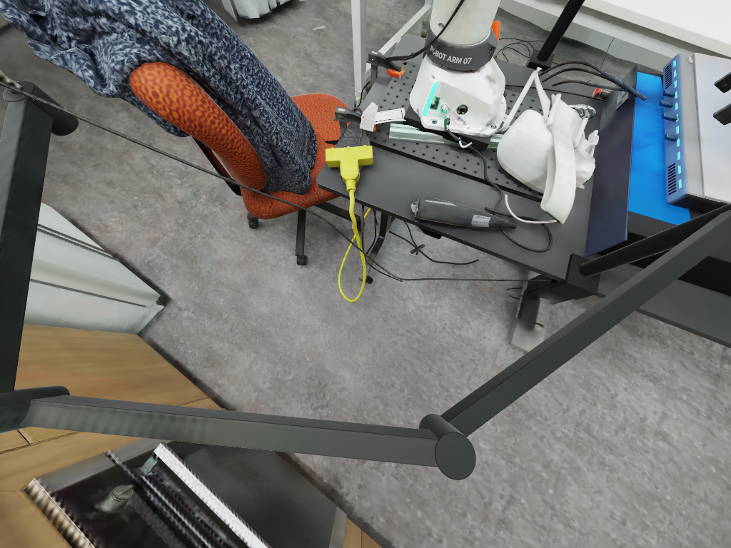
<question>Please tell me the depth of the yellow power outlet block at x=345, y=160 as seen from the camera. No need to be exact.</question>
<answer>Somewhere near 0.56 m.</answer>
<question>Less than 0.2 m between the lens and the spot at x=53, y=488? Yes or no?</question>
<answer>no</answer>
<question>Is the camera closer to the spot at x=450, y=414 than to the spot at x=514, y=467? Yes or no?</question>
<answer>yes</answer>
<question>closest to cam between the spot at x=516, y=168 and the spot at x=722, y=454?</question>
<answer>The nearer one is the spot at x=516, y=168.</answer>
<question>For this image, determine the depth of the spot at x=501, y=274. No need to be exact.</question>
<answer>About 1.31 m from the camera.</answer>
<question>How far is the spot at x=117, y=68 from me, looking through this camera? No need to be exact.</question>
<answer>Approximately 0.44 m.</answer>
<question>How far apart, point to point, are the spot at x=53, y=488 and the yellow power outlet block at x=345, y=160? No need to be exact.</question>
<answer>roughly 0.80 m</answer>
